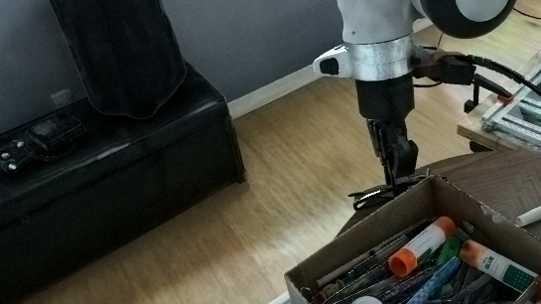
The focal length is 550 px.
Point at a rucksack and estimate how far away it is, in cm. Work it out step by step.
Location: (121, 58)
Endpoints: (70, 53), (167, 13)
Apparent size = √((167 - 70)² + (53 - 13)²) = 105 px
Physical size ≈ 33.8 cm
Distance = focal length · physical size / apparent size = 550 · 33.8 / 105 = 177.0 cm
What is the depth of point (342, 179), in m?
2.201
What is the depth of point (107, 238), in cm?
198.5
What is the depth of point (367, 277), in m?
0.626
